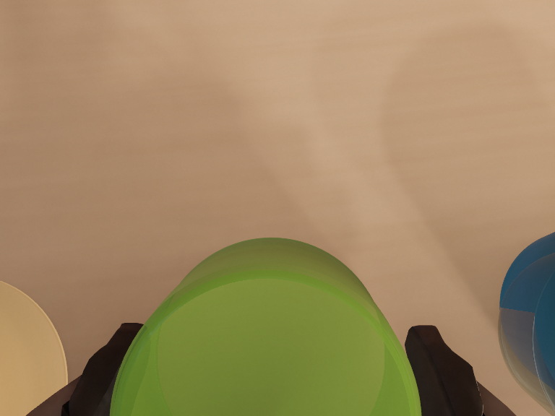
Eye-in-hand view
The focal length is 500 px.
Where along the depth axis is point column 246, row 38, counting from the camera? Use cm.
about 19.4 cm
Where along the depth axis is point column 15, row 146, counting from the camera? Use cm.
about 18.9 cm
Where along the depth axis is point column 414, row 186, counting from the camera? Use cm.
about 18.6 cm
Where along the depth axis is point column 139, row 321, counting from the camera? Use cm.
about 18.0 cm
Where along the depth axis is point column 32, row 25, counting from the camera? Use cm.
about 19.5 cm
Where along the depth axis is point column 460, row 56, counting from the camera? Use cm.
about 19.2 cm
